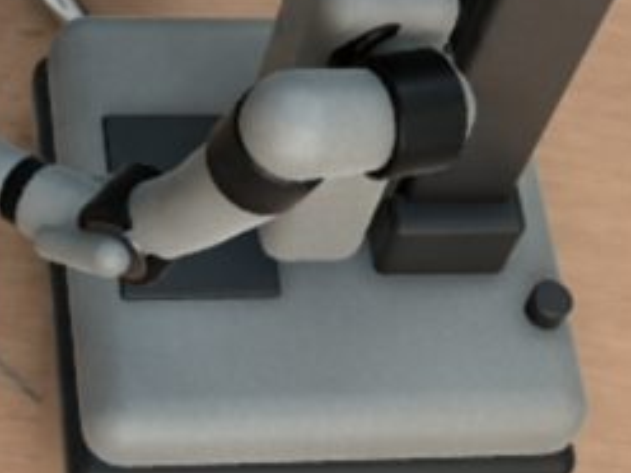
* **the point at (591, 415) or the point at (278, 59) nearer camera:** The point at (278, 59).
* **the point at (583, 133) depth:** 2.58 metres.
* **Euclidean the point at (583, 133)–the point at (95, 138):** 0.62 metres.
